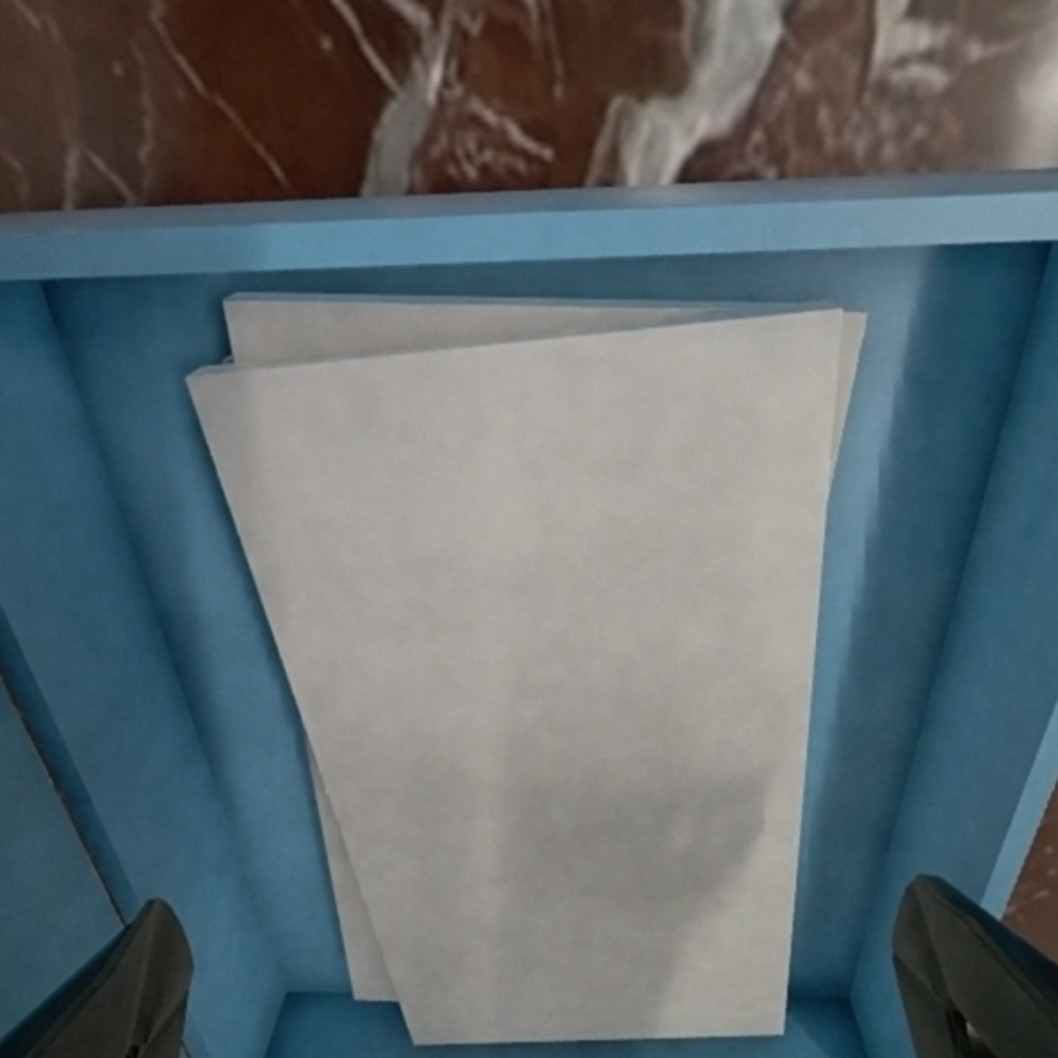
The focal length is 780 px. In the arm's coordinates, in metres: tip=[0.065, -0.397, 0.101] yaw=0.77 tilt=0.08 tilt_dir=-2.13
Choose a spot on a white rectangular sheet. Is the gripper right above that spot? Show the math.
White rectangular sheet: at (606, 503)
Spot straight below the gripper: (547, 777)
Offset right in the image: about 0.009 m
Offset up in the image: about 0.047 m
Image right, in the arm's axes = (cos(yaw), sin(yaw)) = (cos(0.77), sin(0.77)) = (0.718, 0.696)
Image up, in the arm's axes = (-sin(yaw), cos(yaw)) = (-0.696, 0.718)
Move = offset right * image right + offset up * image up = 0.009 * (0.718, 0.696) + 0.047 * (-0.696, 0.718) = (-0.026, 0.040) m
Goal = tip + move = (0.065, -0.397) + (-0.026, 0.040) = (0.039, -0.357) m
Distance to move = sqrt((-0.026)^2 + 0.040^2) = 0.048 m
Lined up (within 0.02 m)? 0.048 >= 0.02, so no
